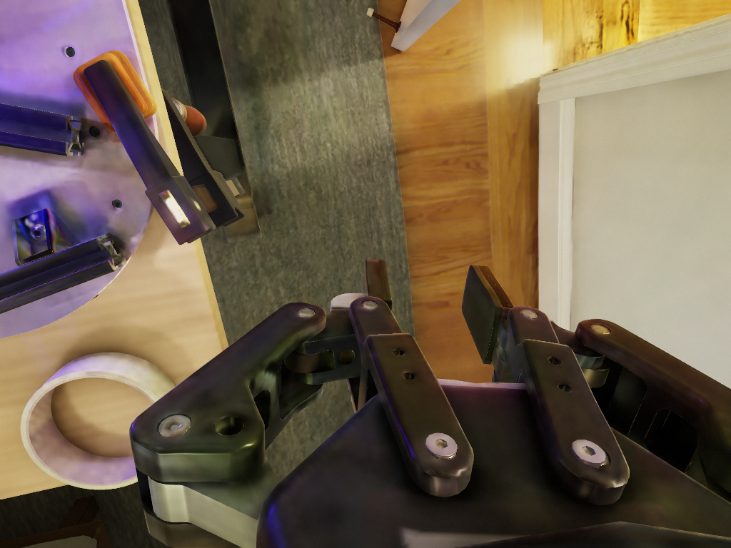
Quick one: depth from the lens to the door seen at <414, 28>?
Depth: 0.838m.
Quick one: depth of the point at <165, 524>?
Depth: 0.080m.
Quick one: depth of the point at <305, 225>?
Depth: 1.083m.
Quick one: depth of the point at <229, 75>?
Depth: 0.963m.
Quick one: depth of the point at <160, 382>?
Depth: 0.275m.
